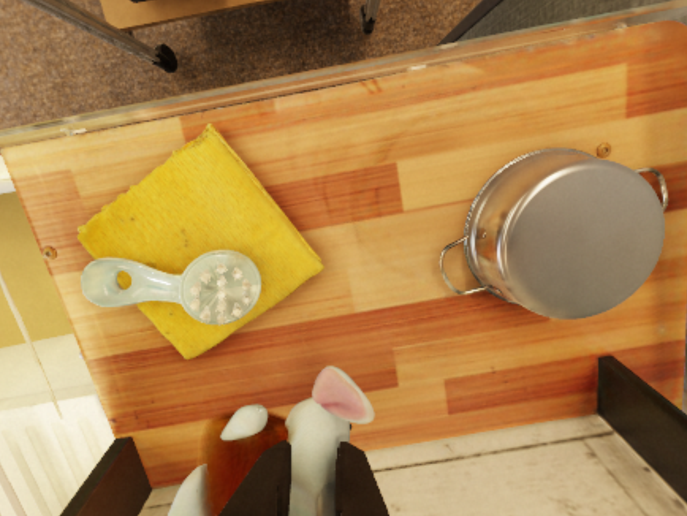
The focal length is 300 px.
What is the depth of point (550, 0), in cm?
28.4
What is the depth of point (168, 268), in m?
0.171
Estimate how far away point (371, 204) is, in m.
0.177
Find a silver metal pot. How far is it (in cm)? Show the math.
Pixel: (576, 258)
Opposite edges: (536, 313), (576, 150)
Size in the image = sqrt((576 - 536)^2 + (313 - 150)^2) = 168 px
True size: about 9.1 cm
Depth = focal length * true size / size in the image = 300 * 9.1 / 168 = 16.2 cm
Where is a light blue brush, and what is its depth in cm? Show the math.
Pixel: (216, 288)
Opposite edges: (80, 288), (260, 288)
Size in the image = 260 - 80 = 180 px
True size: about 9.8 cm
Depth = focal length * true size / size in the image = 300 * 9.8 / 180 = 16.3 cm
